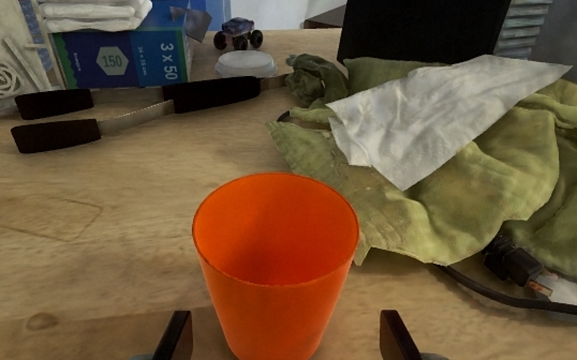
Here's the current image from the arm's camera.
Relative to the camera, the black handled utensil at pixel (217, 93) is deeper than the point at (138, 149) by 6.8 cm.
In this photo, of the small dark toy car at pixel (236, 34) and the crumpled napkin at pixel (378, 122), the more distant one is the small dark toy car.
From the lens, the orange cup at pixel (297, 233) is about 22.1 cm away.
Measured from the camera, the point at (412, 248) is 24.2 cm away.
